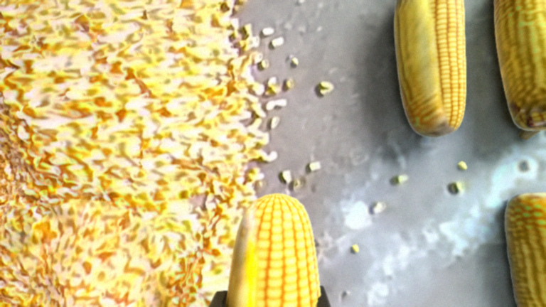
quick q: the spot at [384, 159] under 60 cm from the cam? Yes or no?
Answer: yes
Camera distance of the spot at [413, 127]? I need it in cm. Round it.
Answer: Relative to the camera, the spot at [413, 127] sits at a depth of 26 cm.
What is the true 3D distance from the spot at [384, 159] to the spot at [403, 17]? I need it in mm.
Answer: The spot at [384, 159] and the spot at [403, 17] are 145 mm apart.
